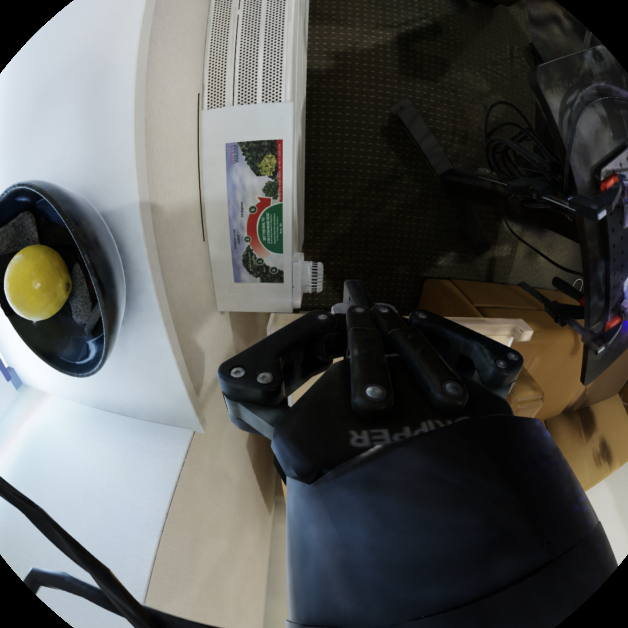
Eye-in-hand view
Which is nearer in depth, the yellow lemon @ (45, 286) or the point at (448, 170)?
the yellow lemon @ (45, 286)
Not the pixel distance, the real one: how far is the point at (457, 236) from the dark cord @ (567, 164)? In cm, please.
83.8 cm
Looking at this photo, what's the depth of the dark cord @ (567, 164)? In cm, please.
17.4 cm
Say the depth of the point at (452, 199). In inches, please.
31.9 in
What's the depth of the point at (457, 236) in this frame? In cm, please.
94.8 cm
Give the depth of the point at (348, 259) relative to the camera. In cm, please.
100.4 cm
